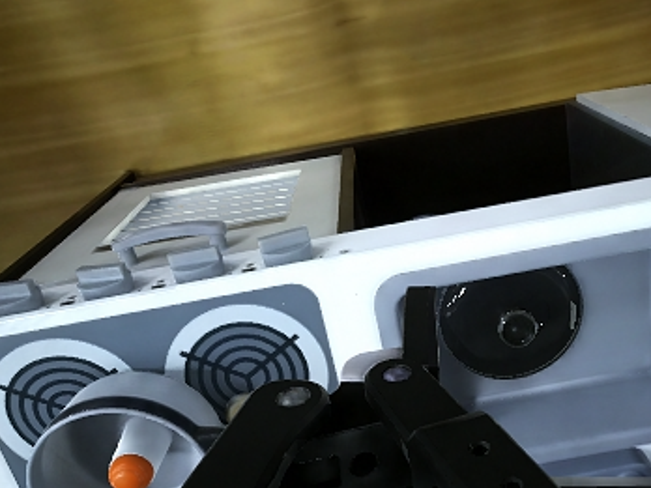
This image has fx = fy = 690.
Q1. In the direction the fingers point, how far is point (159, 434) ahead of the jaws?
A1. 251 mm

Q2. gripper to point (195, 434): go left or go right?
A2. left

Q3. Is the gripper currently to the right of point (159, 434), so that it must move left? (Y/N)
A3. Y

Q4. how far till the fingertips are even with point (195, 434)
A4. 221 mm

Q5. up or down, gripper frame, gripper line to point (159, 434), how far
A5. 224 mm down

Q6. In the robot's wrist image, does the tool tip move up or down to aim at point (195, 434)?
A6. down

